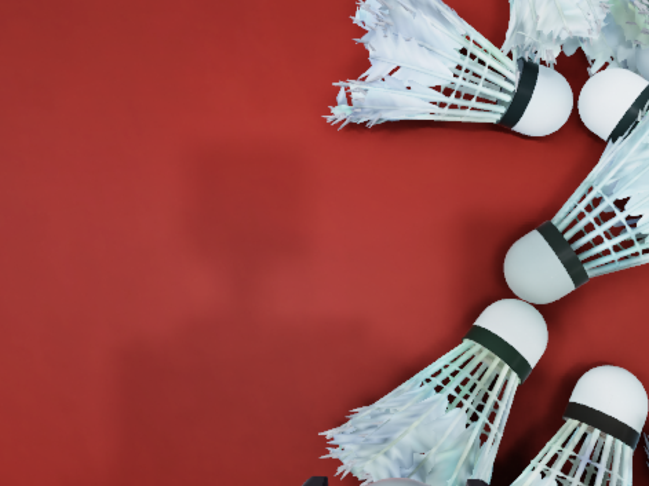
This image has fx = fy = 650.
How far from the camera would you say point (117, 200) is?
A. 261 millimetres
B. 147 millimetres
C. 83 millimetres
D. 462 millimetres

A

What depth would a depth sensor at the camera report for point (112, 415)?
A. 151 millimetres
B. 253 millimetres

B

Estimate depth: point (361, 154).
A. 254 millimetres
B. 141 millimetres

A

